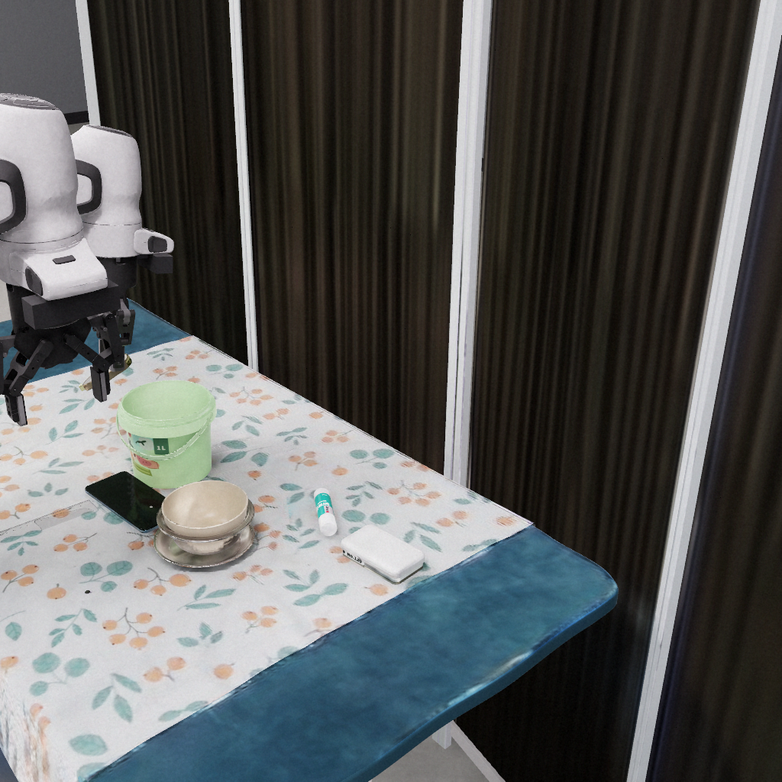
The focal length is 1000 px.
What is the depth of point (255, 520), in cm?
145.1
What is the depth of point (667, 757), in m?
1.408
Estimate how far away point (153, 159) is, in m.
2.601
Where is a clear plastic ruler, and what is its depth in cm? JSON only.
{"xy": [66, 512], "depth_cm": 145.6}
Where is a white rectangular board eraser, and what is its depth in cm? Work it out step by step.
Location: (385, 558)
Edges: (349, 534), (416, 572)
Apparent size = √((416 - 349)² + (572 - 534)²) = 77 px
Actual size ≈ 10.8 cm
Distance from the camera = focal length × actual size / apparent size = 1000 × 10.8 / 77 = 140.3 cm
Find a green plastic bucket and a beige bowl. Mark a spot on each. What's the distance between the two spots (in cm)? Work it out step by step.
Green plastic bucket: pixel (166, 452), depth ≈ 149.0 cm
Beige bowl: pixel (198, 507), depth ≈ 142.5 cm
Offset across the image ≈ 9.6 cm
Depth offset = 149.0 - 142.5 = 6.5 cm
Total distance = √(offset across the image² + depth offset²) = √(9.6² + 6.5²) = 11.6 cm
